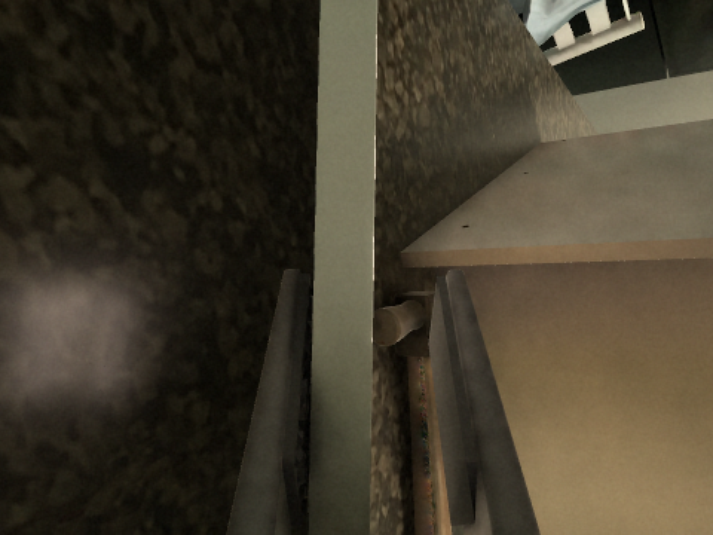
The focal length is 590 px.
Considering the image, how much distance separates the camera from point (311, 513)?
115 mm

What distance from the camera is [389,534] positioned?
1.339 feet

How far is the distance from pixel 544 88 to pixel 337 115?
777mm

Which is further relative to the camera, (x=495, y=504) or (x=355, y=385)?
(x=355, y=385)

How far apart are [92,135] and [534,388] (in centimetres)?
38.2

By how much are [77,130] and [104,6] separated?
5.2cm

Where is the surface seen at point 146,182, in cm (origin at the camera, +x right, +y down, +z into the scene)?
(-8.7, -3.5, 24.2)

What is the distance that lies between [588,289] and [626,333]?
41mm

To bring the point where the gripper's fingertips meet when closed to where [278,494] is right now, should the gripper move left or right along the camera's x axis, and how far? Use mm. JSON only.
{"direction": "left", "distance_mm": 17}

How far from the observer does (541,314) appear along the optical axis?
0.45m

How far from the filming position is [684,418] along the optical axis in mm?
424

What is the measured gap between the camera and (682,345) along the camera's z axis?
40.7 centimetres

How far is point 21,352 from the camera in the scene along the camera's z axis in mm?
197

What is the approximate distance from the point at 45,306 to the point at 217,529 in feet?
0.44

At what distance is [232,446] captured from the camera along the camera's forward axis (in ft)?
0.92

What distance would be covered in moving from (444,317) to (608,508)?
44.0cm

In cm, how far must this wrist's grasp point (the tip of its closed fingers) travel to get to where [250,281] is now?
15.8

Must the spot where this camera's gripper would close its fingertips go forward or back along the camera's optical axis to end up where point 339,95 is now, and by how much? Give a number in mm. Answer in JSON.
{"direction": "back", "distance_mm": 25}

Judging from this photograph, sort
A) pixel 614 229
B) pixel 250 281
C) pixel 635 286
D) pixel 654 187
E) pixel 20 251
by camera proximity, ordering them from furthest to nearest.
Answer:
pixel 654 187
pixel 635 286
pixel 614 229
pixel 250 281
pixel 20 251

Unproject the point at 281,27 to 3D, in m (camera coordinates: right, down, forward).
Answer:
(-0.041, -0.131, 0.321)

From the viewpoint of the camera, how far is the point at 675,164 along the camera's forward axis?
20.25 inches

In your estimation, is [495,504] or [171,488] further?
[171,488]

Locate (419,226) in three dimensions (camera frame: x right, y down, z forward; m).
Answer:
(0.050, -0.032, 0.463)

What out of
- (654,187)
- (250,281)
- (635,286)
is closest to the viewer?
(250,281)

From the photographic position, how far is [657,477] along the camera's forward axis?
1.476 ft

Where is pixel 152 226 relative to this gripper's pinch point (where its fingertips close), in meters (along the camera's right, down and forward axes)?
(-0.089, -0.027, 0.097)

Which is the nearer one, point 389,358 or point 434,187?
point 389,358
